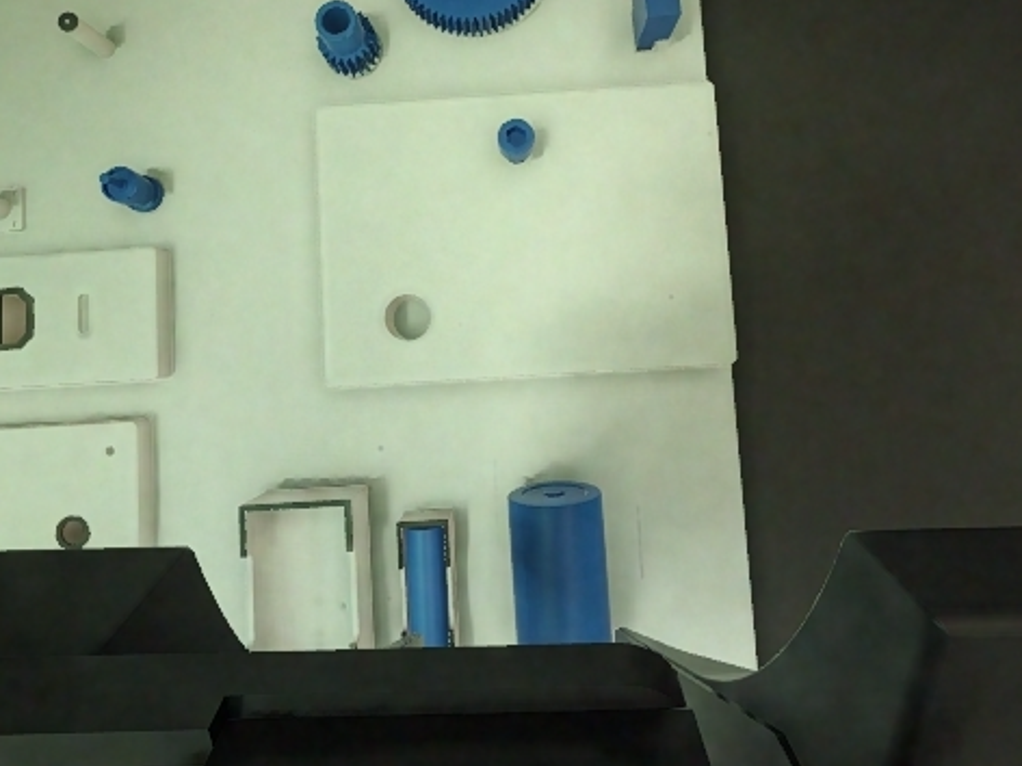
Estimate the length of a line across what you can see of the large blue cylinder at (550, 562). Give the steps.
Real size ~ 3.2 cm
Opposite edges: (511, 565), (606, 559)
Apparent size = sqrt((606 - 511)**2 + (565 - 559)**2) = 95 px
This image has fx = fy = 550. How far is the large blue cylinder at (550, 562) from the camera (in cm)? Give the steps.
Depth = focal length * real size / apparent size = 550 * 3.2 / 95 = 18.5 cm
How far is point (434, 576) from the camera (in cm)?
19.2
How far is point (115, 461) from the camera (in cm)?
20.1
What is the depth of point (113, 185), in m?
0.198
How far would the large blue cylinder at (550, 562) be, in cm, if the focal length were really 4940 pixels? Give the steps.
Depth = focal length * real size / apparent size = 4940 * 3.2 / 95 = 166.4 cm
